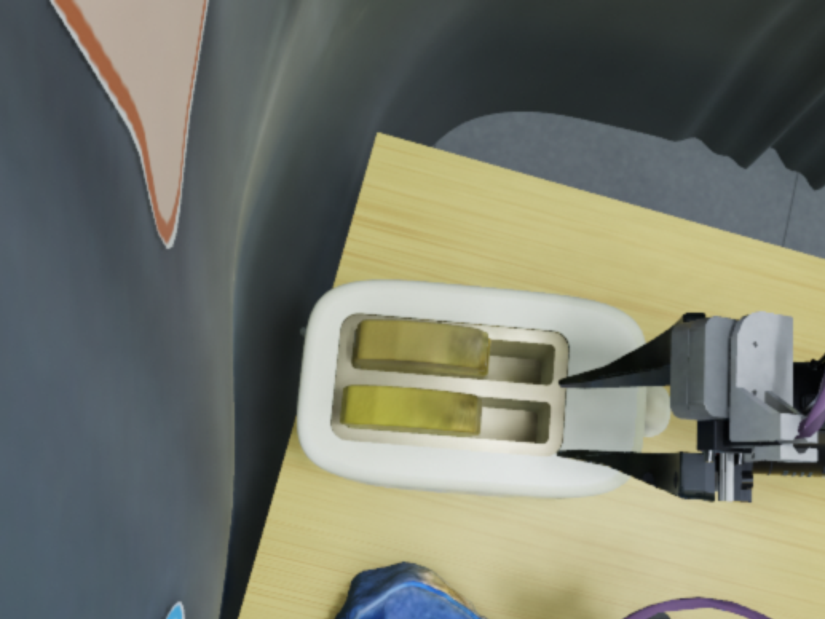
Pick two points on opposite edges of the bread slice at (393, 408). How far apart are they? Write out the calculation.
True size ~ 8.6 cm
Edges: (341, 404), (481, 416)
Apparent size = sqrt((481 - 341)**2 + (416 - 404)**2) = 141 px
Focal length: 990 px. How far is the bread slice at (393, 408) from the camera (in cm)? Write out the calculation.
Distance from the camera = focal length * true size / apparent size = 990 * 8.6 / 141 = 60.4 cm
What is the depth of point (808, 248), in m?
1.660
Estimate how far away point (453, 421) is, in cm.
60.2
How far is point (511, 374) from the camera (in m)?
0.744
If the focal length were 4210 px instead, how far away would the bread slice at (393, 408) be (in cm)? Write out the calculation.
Distance from the camera = focal length * true size / apparent size = 4210 * 8.6 / 141 = 256.8 cm
